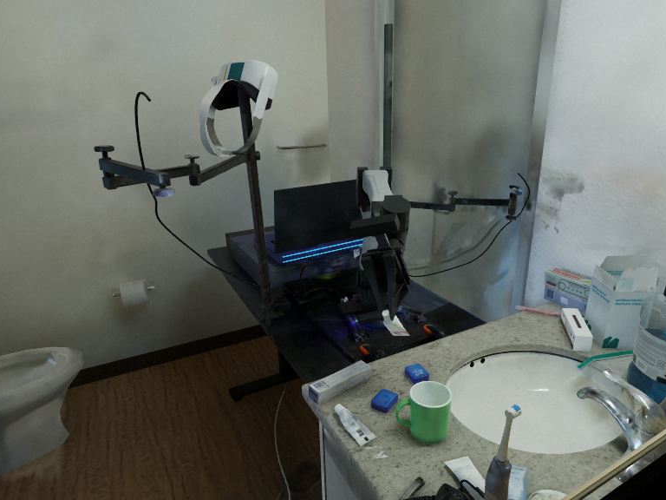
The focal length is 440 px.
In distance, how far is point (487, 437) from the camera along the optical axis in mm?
958

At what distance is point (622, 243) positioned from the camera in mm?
1153

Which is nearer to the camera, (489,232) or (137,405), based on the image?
(489,232)

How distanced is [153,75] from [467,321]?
188.6 centimetres

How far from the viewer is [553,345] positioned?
1078mm

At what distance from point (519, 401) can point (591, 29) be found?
100.3 centimetres

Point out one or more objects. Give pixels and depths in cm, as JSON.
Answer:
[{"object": "green mug", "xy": [430, 400], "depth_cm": 83.3}, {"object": "headset", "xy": [260, 84], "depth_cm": 116.9}, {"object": "faucet", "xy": [651, 422], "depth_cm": 68.4}, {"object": "toothpaste carton", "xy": [358, 374], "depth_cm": 96.0}, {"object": "white squeezed tube", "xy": [349, 423], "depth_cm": 83.2}]

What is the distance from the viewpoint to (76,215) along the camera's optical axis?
2.25m

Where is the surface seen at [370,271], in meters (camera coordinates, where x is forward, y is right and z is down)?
(0.830, 0.072, 0.040)

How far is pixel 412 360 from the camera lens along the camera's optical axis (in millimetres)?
1044

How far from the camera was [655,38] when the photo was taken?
39.36 inches

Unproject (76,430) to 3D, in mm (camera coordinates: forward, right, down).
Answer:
(2140, -1177, 836)

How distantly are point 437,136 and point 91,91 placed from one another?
5.247 feet

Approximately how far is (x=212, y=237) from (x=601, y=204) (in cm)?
199.1

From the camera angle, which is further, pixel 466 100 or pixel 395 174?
pixel 395 174

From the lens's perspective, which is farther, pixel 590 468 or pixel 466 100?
pixel 466 100

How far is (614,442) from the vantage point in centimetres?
76.4

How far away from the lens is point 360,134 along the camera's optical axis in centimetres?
235.0
